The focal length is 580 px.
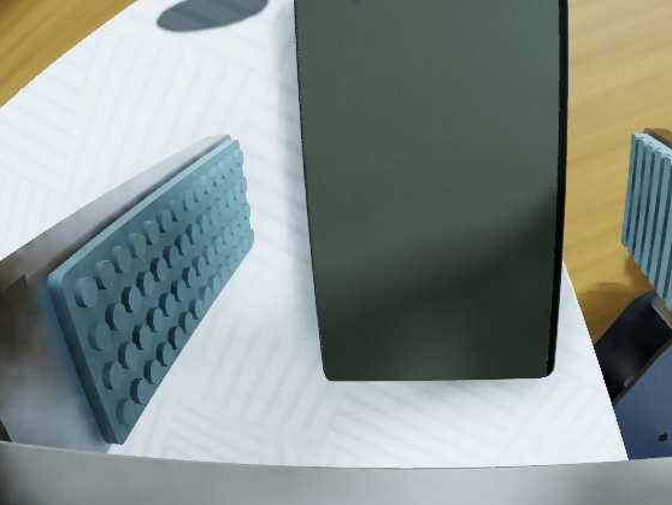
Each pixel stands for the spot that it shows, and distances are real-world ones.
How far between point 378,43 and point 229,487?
0.090 m

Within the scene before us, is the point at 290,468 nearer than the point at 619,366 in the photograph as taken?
Yes

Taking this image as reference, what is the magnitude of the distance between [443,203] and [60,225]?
68 millimetres

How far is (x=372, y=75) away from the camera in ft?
0.333

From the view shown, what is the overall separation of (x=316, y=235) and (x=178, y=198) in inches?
1.43

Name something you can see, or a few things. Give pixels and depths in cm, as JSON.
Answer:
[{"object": "black power bank", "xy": [461, 176], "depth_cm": 10.4}]

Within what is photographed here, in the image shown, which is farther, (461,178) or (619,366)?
(619,366)

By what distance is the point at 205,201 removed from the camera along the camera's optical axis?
9.2cm

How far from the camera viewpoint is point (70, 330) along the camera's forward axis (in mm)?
56

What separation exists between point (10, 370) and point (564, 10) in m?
0.100

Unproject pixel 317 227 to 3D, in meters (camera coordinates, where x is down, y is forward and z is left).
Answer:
(-0.005, 0.112, 0.004)

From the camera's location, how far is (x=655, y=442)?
58.0 centimetres

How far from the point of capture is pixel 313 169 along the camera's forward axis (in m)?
0.108

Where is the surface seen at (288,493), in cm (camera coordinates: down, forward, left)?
(1.0, 2.4, 0.2)

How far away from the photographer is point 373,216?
10.9cm

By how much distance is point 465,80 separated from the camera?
0.099 m

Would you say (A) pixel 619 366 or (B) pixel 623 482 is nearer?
(B) pixel 623 482

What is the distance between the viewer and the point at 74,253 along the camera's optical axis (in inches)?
2.32
